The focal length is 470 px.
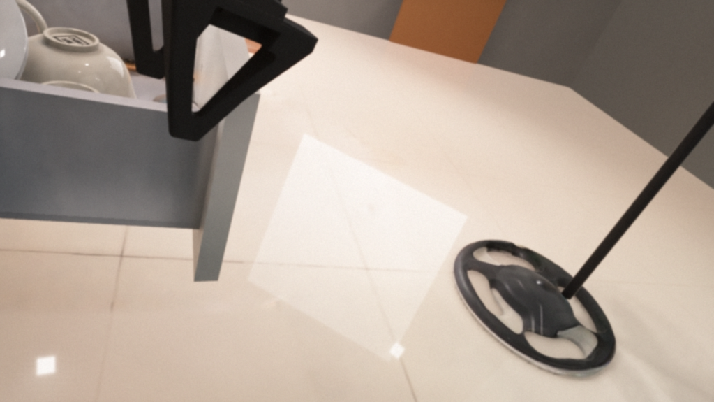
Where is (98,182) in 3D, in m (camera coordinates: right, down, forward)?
(-0.179, -0.013, 0.324)

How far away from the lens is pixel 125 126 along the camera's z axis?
0.306 m

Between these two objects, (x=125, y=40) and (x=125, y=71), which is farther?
(x=125, y=40)

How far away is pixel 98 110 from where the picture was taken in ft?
0.968

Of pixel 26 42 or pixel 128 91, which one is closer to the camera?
pixel 26 42

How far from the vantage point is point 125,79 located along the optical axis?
46.5 centimetres

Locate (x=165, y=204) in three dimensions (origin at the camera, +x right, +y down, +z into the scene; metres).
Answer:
(-0.143, 0.003, 0.349)

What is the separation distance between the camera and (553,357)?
127.7 cm

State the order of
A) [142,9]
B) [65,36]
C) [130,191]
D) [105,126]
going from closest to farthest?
[142,9]
[105,126]
[130,191]
[65,36]

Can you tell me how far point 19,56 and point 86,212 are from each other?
0.150 meters

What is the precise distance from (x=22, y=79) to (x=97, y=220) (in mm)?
177

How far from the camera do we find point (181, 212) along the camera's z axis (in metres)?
0.358

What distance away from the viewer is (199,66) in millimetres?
531

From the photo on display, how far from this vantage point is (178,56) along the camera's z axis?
0.193 meters

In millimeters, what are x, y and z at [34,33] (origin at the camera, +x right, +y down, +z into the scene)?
(-359, -186, 521)

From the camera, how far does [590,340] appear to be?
1.369m

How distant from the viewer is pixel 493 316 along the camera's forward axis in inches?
52.11

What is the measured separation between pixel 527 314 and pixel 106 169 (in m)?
1.296

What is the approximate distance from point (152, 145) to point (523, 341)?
1209 millimetres

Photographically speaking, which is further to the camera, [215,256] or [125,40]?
[125,40]

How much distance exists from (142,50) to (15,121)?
0.097m

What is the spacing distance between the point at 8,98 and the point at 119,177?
3.04 inches

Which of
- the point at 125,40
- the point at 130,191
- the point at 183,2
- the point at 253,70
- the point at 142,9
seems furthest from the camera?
the point at 125,40
